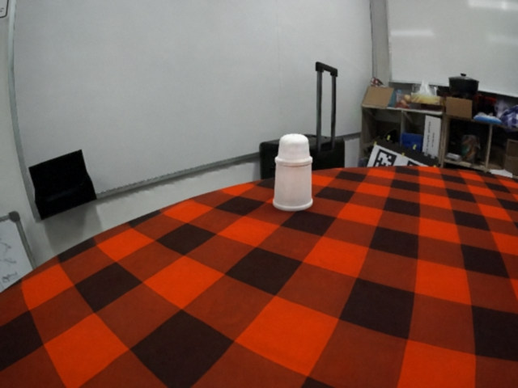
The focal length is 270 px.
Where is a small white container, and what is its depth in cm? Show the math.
Location: (299, 162)
Edges: (292, 134), (292, 210)
Size in pixels = 210 - 134 = 76 px
Physical size ≈ 7.5 cm
Distance from the camera = focal length * physical size / size in pixels = 270 * 7.5 / 76 = 26.6 cm
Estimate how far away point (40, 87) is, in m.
0.61
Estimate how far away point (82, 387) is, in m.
0.08
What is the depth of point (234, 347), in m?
0.12
